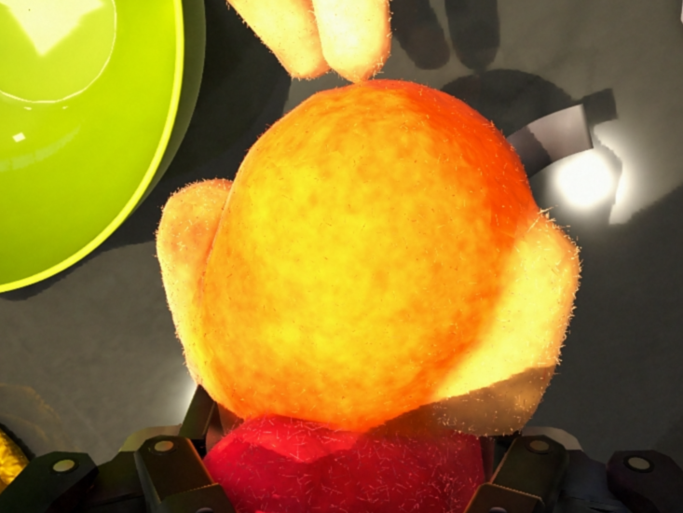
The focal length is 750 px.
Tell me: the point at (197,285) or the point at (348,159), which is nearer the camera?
the point at (348,159)

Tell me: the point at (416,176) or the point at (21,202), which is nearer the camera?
the point at (416,176)

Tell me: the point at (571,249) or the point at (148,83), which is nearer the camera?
the point at (571,249)

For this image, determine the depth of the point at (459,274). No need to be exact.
14 cm

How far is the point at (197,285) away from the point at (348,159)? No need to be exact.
5 cm

